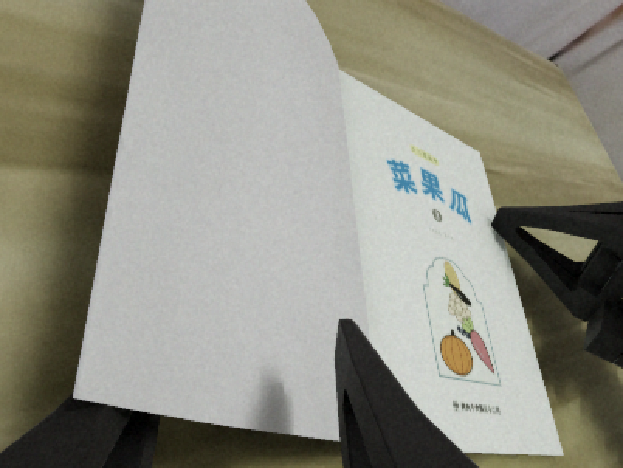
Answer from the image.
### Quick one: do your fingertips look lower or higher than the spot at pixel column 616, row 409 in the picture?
Higher

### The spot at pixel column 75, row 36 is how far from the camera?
Roughly 0.178 meters

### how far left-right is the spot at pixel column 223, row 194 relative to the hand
Left by 0.008 meters

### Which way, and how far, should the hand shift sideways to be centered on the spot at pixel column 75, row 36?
Left by 0.070 meters

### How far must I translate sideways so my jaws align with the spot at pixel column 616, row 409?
Right by 0.240 meters

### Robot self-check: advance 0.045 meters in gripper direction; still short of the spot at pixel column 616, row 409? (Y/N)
Y

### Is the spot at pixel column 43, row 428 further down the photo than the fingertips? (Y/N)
Y

